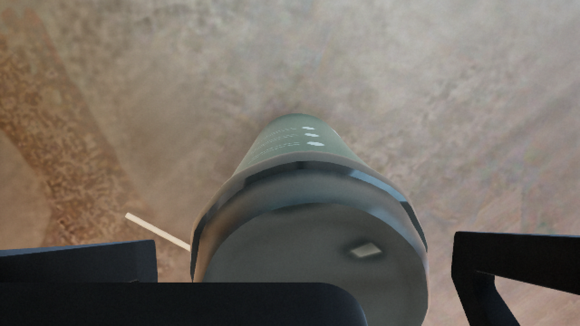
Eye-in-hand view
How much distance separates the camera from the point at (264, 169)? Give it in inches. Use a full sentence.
The estimated depth of the point at (264, 169) from the camera is 5.6 inches.
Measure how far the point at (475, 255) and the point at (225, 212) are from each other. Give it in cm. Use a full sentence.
The point at (475, 255) and the point at (225, 212) sit about 7.2 centimeters from each other.
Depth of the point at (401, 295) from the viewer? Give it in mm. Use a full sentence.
The point at (401, 295) lies at roughly 137 millimeters from the camera.
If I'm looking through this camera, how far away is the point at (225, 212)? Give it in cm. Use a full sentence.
Measured from the camera, the point at (225, 212) is 13.8 centimeters away.
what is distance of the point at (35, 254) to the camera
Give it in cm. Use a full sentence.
In this image, the depth of the point at (35, 254) is roughly 7.2 centimeters.
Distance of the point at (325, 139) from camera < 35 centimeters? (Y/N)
Y.
